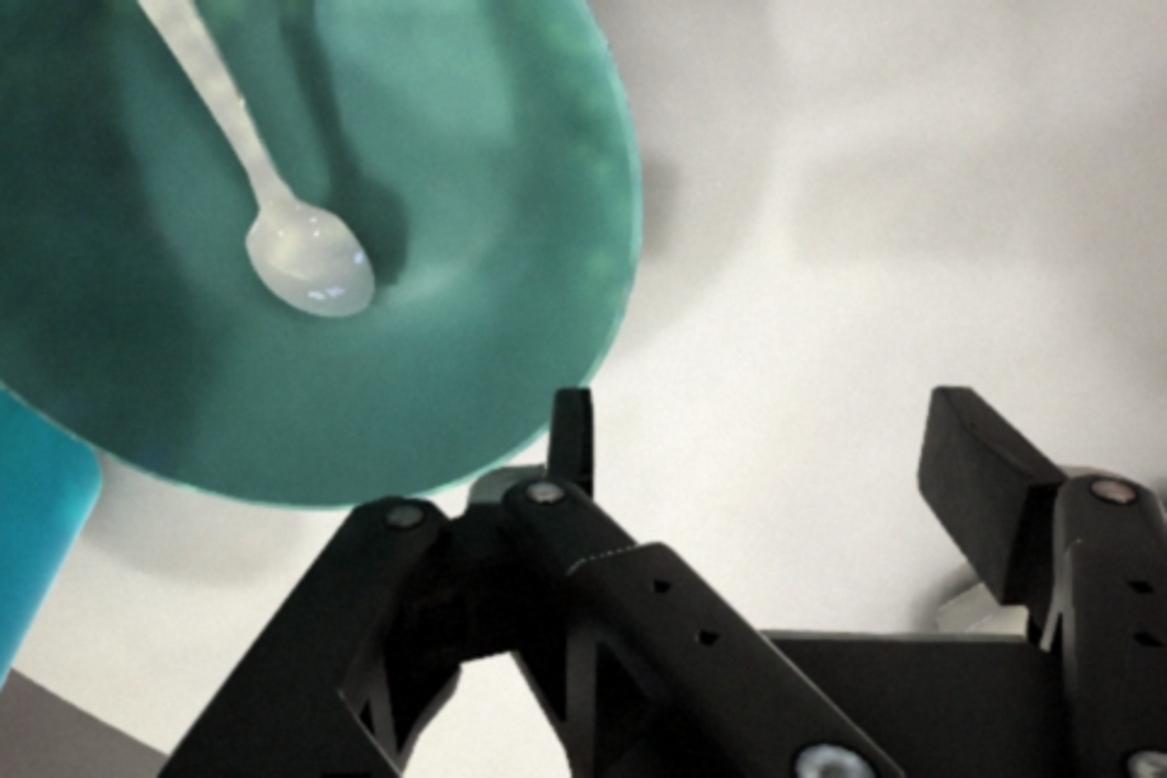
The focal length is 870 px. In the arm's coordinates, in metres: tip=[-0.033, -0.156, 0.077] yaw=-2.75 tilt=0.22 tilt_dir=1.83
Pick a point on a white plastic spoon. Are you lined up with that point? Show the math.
White plastic spoon: pixel (295, 266)
Going straight down, the gripper lands at: (701, 200)
Gap right in the picture: about -0.110 m
Gap up in the picture: about -0.005 m
Picture right, in the arm's axes = (cos(yaw), sin(yaw)) = (cos(-2.75), sin(-2.75)) = (-0.924, -0.382)
Picture up, in the arm's axes = (-sin(yaw), cos(yaw)) = (0.382, -0.924)
Move = gap right * picture right + gap up * picture up = -0.110 * (-0.924, -0.382) + (-0.005) * (0.382, -0.924) = (0.100, 0.047) m
Target = tip + move = (-0.033, -0.156) + (0.100, 0.047) = (0.067, -0.109) m
Distance to move = sqrt(0.100^2 + 0.047^2) = 0.110 m
Lined up (within 0.02 m)? 0.110 >= 0.02, so no
